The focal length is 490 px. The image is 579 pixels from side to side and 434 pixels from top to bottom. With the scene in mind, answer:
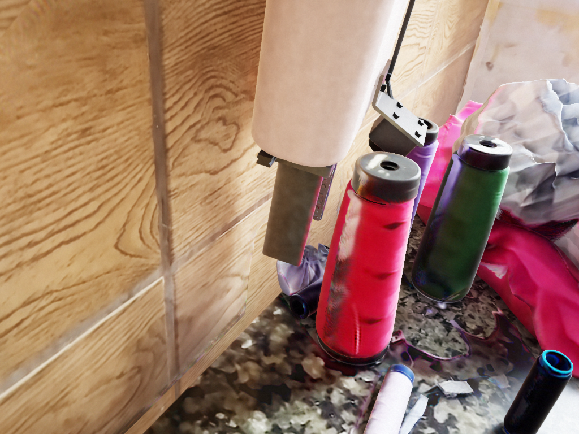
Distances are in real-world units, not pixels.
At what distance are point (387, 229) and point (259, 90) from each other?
96 mm

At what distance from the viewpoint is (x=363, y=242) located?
260mm

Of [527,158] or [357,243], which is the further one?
[527,158]

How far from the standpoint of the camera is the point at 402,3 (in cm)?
24.6

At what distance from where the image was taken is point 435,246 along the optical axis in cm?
34.1

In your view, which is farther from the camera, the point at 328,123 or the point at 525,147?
the point at 525,147

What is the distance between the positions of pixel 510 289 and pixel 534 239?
0.128 ft

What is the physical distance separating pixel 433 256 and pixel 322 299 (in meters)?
0.095

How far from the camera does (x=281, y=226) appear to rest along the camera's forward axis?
0.998 feet

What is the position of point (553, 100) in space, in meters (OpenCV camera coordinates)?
(0.188, -0.083, 0.351)

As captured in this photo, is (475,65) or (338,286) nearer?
(338,286)

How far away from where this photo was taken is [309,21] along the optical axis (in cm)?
18.9

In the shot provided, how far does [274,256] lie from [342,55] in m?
0.158

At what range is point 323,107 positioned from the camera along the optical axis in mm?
208

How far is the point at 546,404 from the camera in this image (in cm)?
25.0

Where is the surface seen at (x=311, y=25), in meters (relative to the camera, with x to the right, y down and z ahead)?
(0.009, -0.074, 0.189)

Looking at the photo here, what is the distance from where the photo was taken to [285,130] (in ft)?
0.717
